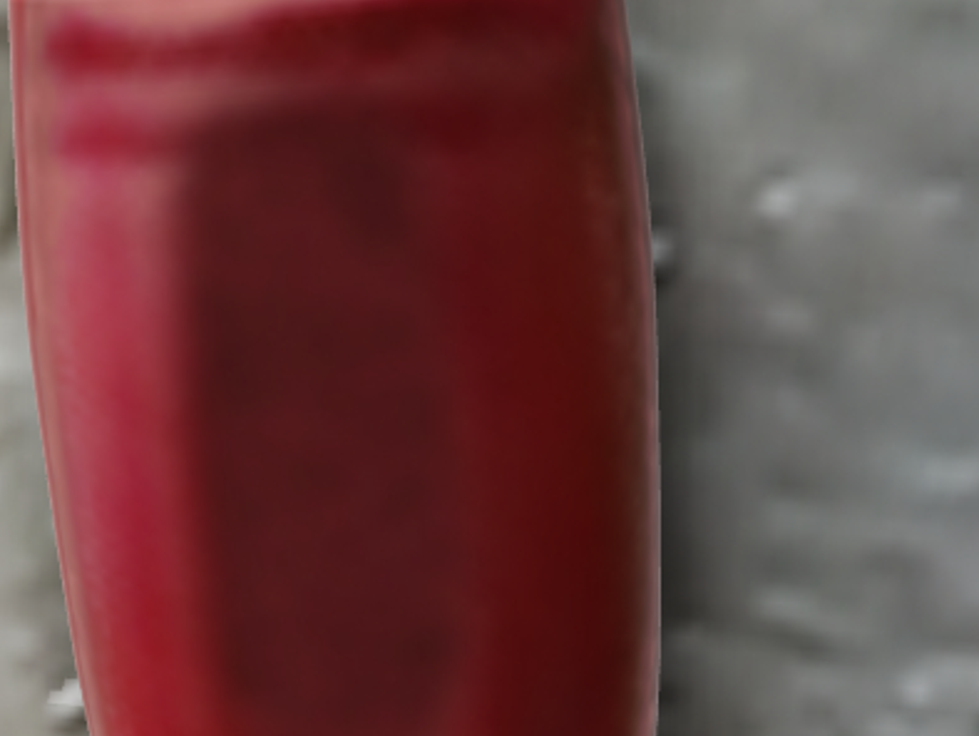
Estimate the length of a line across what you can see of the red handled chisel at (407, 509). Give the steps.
Physical span ≈ 3.5 cm
Edges: (55, 539), (660, 488)
Span in the image = sqrt((660 - 55)^2 + (539 - 488)^2) = 607 px
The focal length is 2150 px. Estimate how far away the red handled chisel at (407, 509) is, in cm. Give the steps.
Distance from the camera = focal length * physical span / span in the image = 2150 * 3.5 / 607 = 12.4 cm
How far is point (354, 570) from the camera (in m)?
0.12
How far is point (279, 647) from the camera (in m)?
0.12
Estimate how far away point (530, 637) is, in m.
0.12
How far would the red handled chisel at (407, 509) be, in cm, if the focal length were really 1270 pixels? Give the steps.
Distance from the camera = focal length * physical span / span in the image = 1270 * 3.5 / 607 = 7.3 cm
